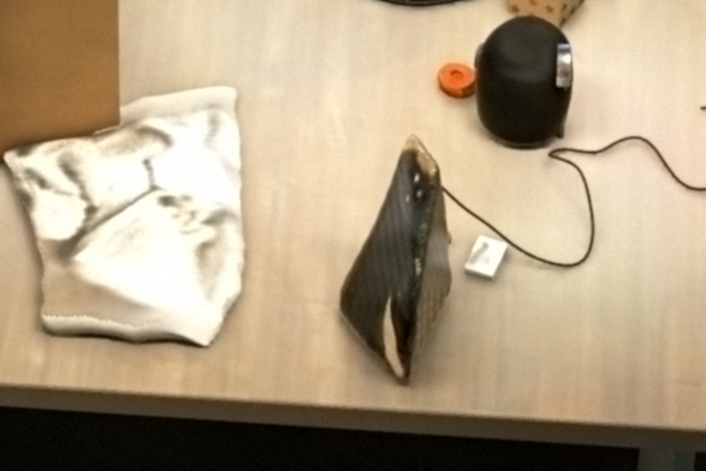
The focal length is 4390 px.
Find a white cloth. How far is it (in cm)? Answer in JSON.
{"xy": [134, 193], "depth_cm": 403.9}
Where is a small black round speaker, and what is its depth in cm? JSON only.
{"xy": [528, 92], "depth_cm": 405.4}
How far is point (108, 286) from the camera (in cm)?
393.9
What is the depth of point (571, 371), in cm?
390.5
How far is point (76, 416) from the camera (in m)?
4.825
